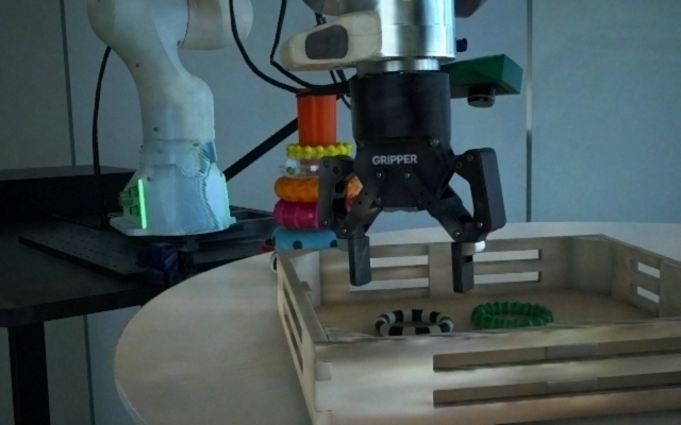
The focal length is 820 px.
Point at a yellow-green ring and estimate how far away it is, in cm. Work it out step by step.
Location: (302, 151)
Opposite edges: (287, 150), (349, 149)
Size in pixels = sqrt((349 - 287)**2 + (150 - 149)**2) = 62 px
True size ~ 6.3 cm
Depth = focal length * true size / size in pixels = 820 * 6.3 / 62 = 83.3 cm
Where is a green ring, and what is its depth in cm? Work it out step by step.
Location: (538, 318)
Opposite edges: (470, 317), (551, 311)
Size in pixels = sqrt((551 - 470)**2 + (317 - 311)**2) = 81 px
True size ~ 6.4 cm
Depth = focal length * true size / size in pixels = 820 * 6.4 / 81 = 64.8 cm
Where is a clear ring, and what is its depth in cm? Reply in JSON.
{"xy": [309, 171], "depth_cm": 80.4}
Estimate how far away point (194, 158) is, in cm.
123.0
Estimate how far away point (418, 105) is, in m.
0.584
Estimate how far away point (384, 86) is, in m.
0.583
